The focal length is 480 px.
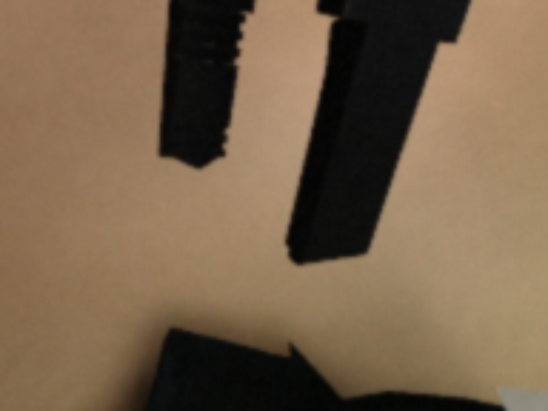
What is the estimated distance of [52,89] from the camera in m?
0.26

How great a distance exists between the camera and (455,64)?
0.38 m

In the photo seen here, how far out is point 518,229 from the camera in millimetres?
334

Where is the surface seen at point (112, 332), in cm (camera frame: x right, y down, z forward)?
(-7.5, 6.0, 22.2)

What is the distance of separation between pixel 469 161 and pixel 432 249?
8.5cm

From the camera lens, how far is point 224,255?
0.837ft

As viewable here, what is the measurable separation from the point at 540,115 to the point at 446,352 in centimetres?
23.3

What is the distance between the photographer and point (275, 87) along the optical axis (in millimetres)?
313

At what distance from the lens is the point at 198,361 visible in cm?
20.5

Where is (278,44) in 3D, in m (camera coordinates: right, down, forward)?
(0.004, -0.111, 0.329)

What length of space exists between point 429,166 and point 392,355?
0.14 m

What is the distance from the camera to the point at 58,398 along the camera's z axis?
0.671 ft

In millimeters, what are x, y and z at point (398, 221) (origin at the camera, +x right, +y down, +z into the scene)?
(80, 10, 302)

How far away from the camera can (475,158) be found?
1.142ft

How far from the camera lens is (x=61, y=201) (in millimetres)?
238
